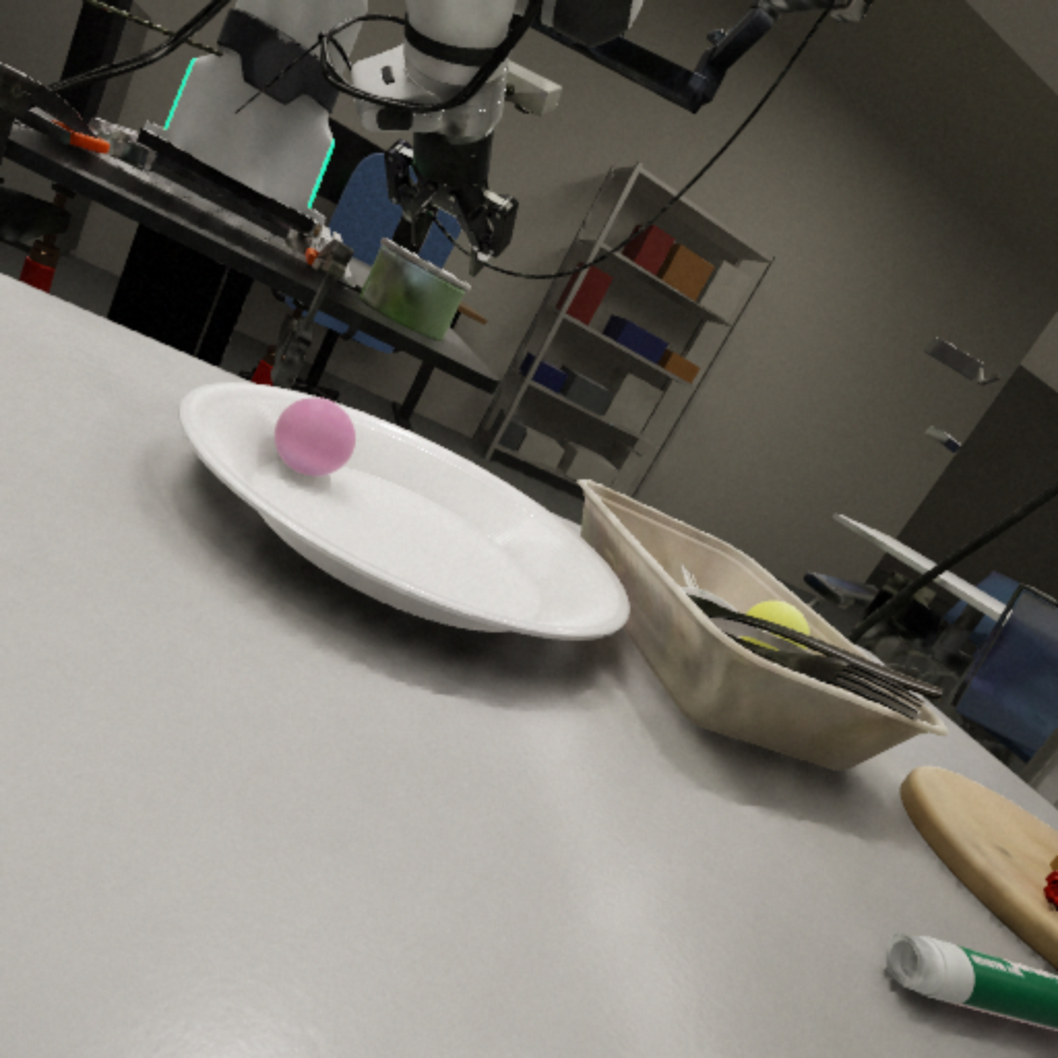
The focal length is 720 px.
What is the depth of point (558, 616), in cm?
34.1
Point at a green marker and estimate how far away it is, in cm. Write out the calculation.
Location: (1015, 982)
Endpoints: (966, 1005), (982, 952)
Size in pixels = sqrt((982 - 966)^2 + (1005 - 952)^2) = 55 px
True size: about 1.7 cm
Depth = focal length * true size / size in pixels = 720 * 1.7 / 55 = 22.3 cm
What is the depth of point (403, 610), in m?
0.290
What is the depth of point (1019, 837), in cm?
37.7
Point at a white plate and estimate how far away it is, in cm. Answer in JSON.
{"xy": [401, 494], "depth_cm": 41.9}
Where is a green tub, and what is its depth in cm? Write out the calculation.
Location: (399, 296)
Endpoints: (370, 273), (454, 315)
Size in pixels = sqrt((454 - 370)^2 + (315 - 273)^2) = 94 px
True size: about 9.6 cm
Depth = focal length * true size / size in pixels = 720 * 9.6 / 94 = 73.5 cm
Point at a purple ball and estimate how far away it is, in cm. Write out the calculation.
Location: (321, 443)
Endpoints: (315, 396), (315, 477)
Size in pixels = 477 - 396 = 81 px
True size: about 4.0 cm
Depth = focal length * true size / size in pixels = 720 * 4.0 / 81 = 35.6 cm
